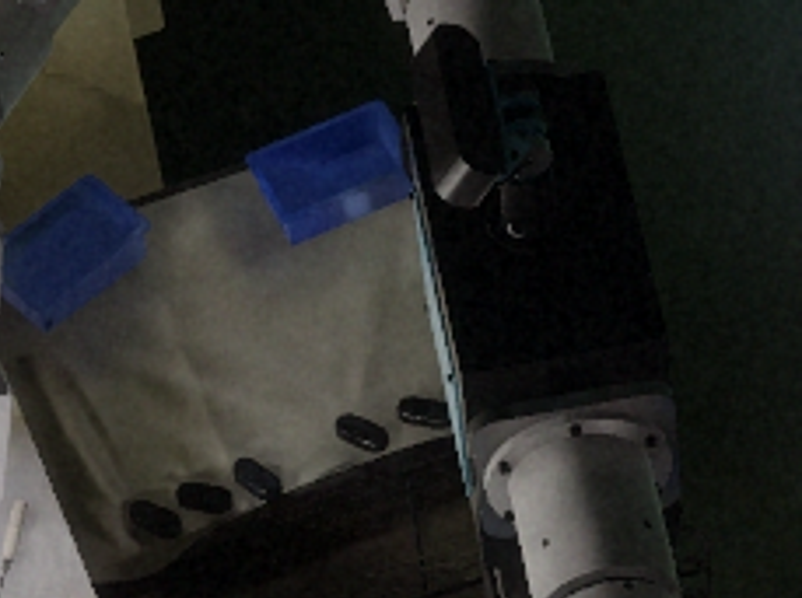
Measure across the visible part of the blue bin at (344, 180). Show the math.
True span ≈ 10.4 cm
Opposite edges: (313, 125), (354, 219)
Span in pixels = sqrt((354 - 313)^2 + (219 - 125)^2) = 103 px
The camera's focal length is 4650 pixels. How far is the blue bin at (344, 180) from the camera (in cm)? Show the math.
Depth = focal length * true span / span in pixels = 4650 * 10.4 / 103 = 469.5 cm
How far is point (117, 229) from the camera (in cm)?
470.9
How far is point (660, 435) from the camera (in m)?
3.695
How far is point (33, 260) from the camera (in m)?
4.707
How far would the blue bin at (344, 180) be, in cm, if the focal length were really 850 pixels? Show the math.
Depth = focal length * true span / span in pixels = 850 * 10.4 / 103 = 85.8 cm
